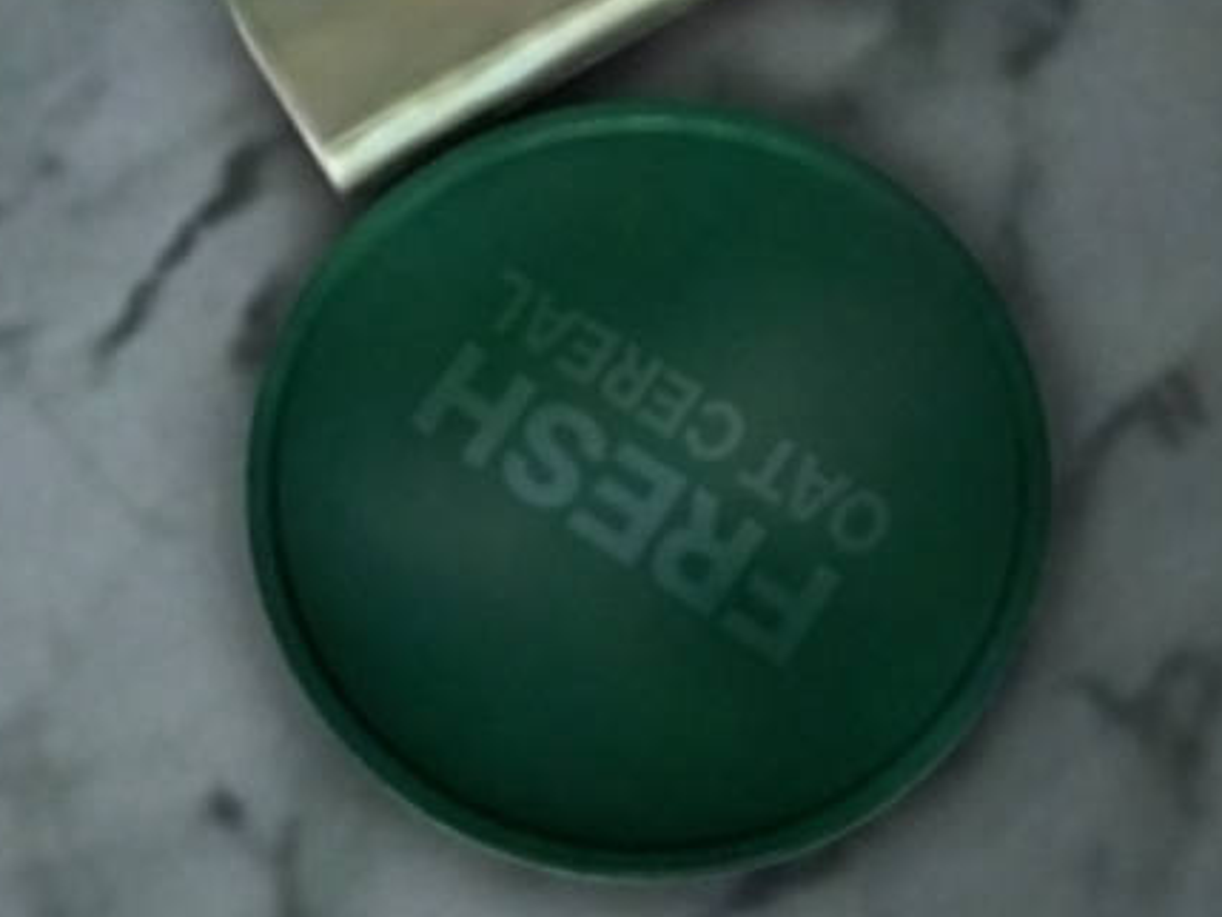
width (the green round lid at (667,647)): 0.084 m
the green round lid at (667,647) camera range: 0.214 m
